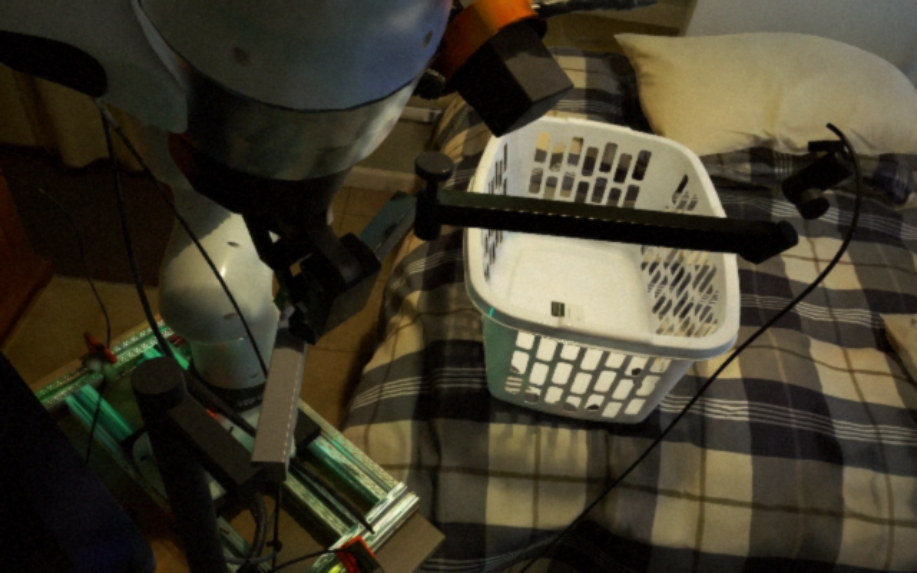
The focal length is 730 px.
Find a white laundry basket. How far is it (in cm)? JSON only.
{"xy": [589, 351], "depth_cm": 130.0}
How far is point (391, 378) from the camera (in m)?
1.307
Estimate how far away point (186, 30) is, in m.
0.175
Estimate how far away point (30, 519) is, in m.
0.736
